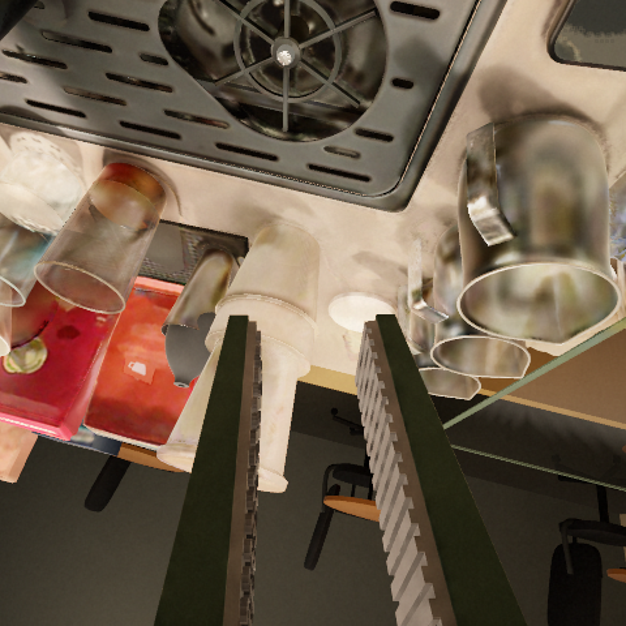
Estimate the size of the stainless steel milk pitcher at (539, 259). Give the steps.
True size ≈ 12.2 cm
Edges: (538, 342), (541, 117)
Size in the image = √((541 − 538)² + (342 − 117)²) = 225 px
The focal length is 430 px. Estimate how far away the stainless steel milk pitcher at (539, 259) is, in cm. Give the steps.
Depth = focal length × true size ÷ size in the image = 430 × 12.2 ÷ 225 = 23.3 cm
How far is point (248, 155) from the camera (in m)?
0.308
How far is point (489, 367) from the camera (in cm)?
30.6
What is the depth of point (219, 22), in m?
0.257
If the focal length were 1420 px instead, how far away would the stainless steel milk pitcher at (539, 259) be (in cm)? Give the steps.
Depth = focal length × true size ÷ size in the image = 1420 × 12.2 ÷ 225 = 77.0 cm
